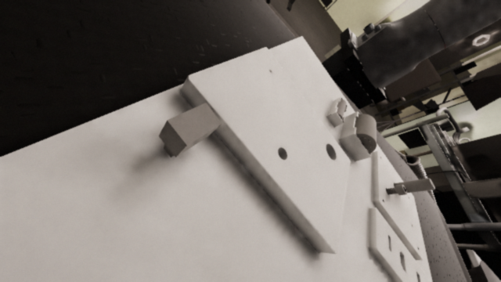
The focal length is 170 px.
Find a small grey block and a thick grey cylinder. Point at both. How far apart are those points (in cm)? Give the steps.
Small grey block: at (184, 136), depth ≈ 6.7 cm
Thick grey cylinder: at (367, 123), depth ≈ 22.5 cm
Offset in the image plane ≈ 18.2 cm
Depth offset = 22.5 - 6.7 = 15.8 cm
Total distance = √(offset in the image plane² + depth offset²) = √(18.2² + 15.8²) = 24.1 cm
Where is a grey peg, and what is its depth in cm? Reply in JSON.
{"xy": [419, 183], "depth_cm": 24.3}
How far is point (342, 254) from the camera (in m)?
0.14
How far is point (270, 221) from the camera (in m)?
0.11
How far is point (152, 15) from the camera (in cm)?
12.1
